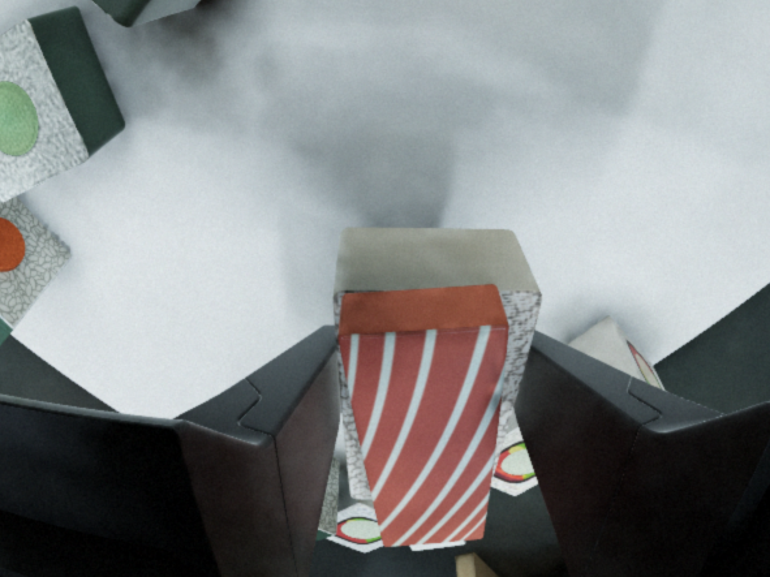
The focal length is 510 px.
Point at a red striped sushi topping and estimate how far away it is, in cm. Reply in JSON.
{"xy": [424, 361], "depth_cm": 7.7}
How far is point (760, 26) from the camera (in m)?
0.11
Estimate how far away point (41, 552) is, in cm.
3.3
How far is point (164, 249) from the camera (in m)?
0.14
